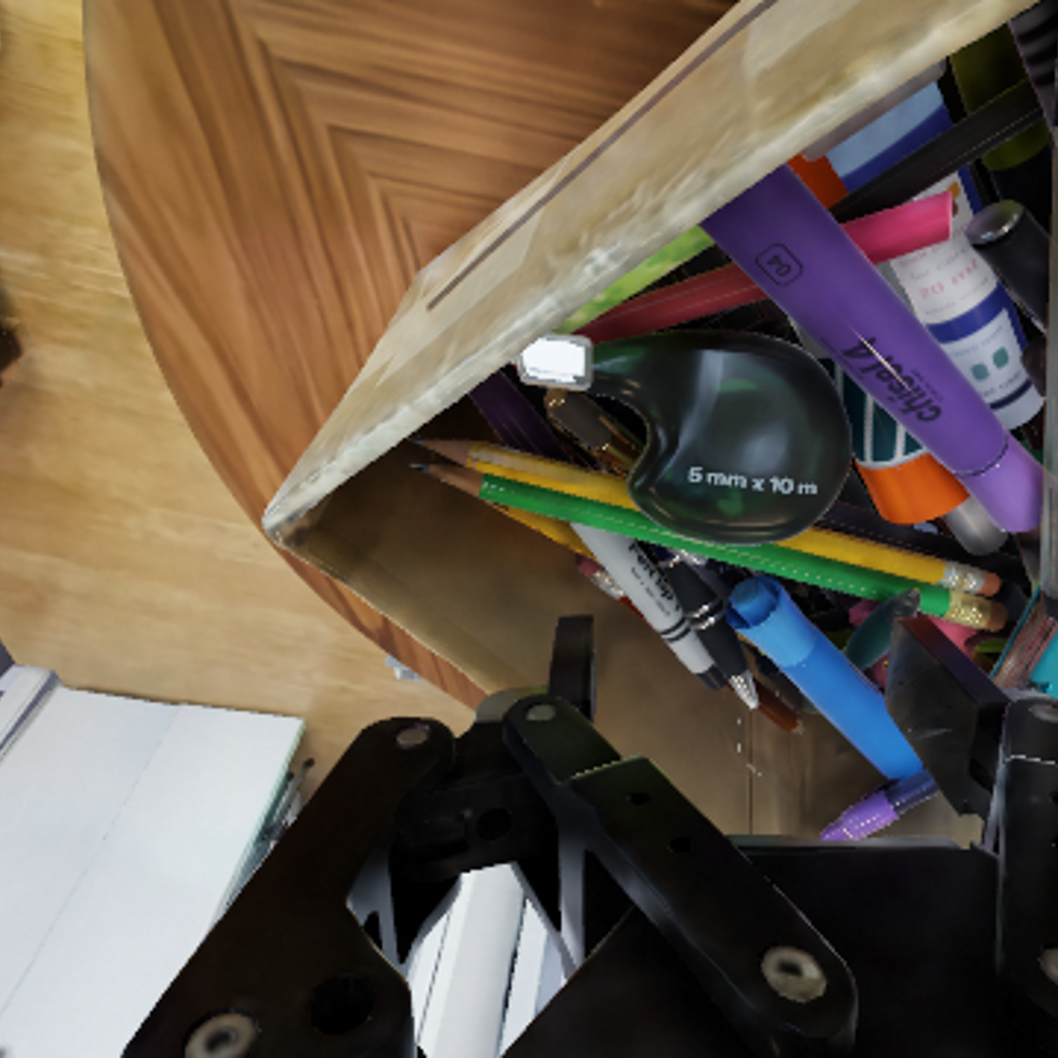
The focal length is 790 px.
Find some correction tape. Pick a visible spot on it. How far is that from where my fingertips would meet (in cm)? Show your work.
Where the fingertips would meet: at (733, 646), depth ≈ 17.1 cm
Correction tape: at (765, 462), depth ≈ 18.3 cm
Ahead = object depth - fingertip depth = 18.3 - 17.1 = 1.2 cm
Right of the fingertips ≈ 0.9 cm
Down from the fingertips ≈ -4.1 cm
Total distance = √(ahead² + right² + down²) = √(1.2² + 0.9² + (-4.1)²) = 4.4 cm
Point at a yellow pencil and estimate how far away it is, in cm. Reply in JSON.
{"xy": [574, 483], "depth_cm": 19.6}
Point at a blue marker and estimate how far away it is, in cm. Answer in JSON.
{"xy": [833, 671], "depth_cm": 23.4}
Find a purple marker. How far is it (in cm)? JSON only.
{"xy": [956, 412], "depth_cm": 16.8}
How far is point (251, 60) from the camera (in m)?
0.201
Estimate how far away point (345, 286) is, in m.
0.245
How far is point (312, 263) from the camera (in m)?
0.241
